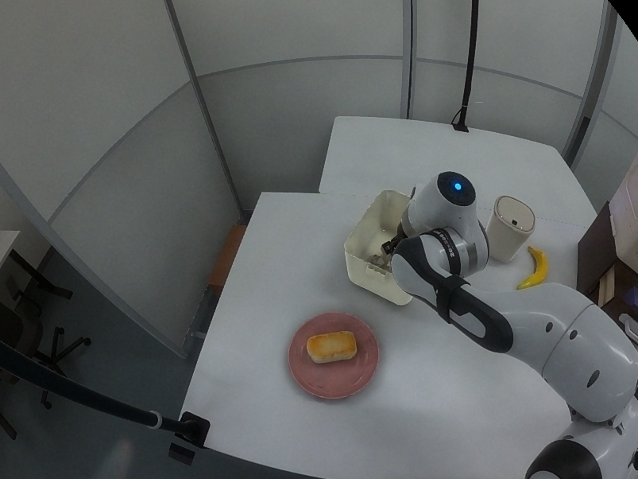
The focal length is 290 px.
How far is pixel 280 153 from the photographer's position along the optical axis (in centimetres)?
154.2

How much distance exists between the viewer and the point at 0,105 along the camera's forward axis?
348 millimetres

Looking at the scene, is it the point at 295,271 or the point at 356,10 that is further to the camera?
the point at 356,10

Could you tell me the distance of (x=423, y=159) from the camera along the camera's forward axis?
1.061 m

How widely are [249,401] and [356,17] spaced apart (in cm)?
137.0

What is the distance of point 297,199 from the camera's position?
949mm

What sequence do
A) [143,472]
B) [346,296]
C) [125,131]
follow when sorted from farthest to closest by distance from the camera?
[143,472] > [125,131] > [346,296]

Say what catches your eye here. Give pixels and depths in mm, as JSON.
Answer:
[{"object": "yellow banana", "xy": [543, 274], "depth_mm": 649}, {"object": "pink plate", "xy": [344, 378], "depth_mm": 567}, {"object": "beige lidded container", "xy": [504, 235], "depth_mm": 663}]

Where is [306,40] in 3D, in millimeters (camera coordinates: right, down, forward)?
(-28, -864, 1048)

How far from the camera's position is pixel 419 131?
3.943 ft

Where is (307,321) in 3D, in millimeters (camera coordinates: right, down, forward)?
(-25, 185, 637)

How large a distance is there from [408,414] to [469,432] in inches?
5.97

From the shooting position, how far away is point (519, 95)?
41.90 inches

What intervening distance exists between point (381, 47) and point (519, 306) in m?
1.175

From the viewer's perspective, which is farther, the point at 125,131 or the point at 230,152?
the point at 230,152

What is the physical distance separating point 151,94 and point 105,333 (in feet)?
4.999

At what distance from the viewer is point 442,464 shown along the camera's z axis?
42.5 centimetres

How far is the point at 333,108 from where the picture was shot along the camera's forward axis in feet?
4.280
